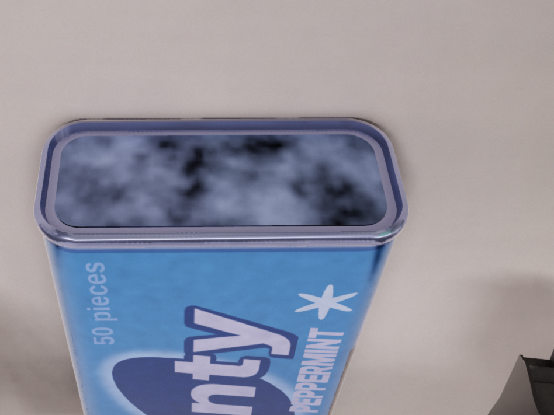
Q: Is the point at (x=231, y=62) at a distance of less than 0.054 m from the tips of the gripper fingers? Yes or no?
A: yes
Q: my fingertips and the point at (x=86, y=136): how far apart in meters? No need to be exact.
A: 0.04 m
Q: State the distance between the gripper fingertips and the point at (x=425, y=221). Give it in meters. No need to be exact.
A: 0.04 m
